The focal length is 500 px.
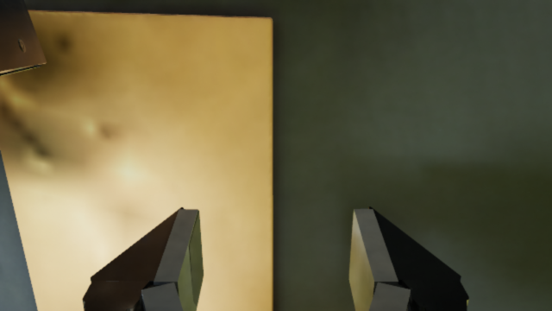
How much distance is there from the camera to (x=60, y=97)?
0.21 meters

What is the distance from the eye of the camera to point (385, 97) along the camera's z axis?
7.55 inches

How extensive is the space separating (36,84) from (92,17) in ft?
0.14

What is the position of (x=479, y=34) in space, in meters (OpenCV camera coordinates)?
(0.072, -0.042, 0.177)

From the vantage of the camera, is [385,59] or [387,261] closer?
[387,261]

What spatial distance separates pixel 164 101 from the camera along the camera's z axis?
205 millimetres

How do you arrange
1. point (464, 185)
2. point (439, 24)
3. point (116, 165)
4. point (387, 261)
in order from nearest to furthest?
point (387, 261), point (439, 24), point (464, 185), point (116, 165)

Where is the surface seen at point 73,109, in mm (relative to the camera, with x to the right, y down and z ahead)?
(-86, -20, 214)

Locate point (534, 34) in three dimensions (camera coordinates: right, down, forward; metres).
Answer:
(0.089, -0.042, 0.174)

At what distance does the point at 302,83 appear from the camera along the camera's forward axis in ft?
0.64

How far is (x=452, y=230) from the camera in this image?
0.21 meters

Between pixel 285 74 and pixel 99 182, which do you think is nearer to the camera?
pixel 285 74

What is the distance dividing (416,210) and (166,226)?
0.354 ft

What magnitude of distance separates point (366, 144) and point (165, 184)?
8.9 centimetres

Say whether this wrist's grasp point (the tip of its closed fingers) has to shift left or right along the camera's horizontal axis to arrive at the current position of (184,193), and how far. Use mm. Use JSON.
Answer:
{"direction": "left", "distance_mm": 40}

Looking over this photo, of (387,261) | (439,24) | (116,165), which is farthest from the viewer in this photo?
(116,165)

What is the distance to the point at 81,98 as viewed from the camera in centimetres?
21.1

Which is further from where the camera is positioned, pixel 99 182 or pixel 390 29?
pixel 99 182

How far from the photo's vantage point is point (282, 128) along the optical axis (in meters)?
0.20

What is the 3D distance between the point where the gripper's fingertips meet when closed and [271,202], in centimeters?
4.9

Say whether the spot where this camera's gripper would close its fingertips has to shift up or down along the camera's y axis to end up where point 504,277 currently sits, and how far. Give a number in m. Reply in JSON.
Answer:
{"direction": "down", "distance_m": 0.024}

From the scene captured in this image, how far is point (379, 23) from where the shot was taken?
18.2 cm

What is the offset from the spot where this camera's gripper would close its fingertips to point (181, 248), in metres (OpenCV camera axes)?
(-0.026, -0.003, -0.027)

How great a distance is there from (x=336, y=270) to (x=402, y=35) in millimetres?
107

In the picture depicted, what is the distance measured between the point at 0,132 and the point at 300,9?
14.5cm

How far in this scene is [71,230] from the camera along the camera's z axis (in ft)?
0.79

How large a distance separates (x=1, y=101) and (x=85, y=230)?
0.225 ft
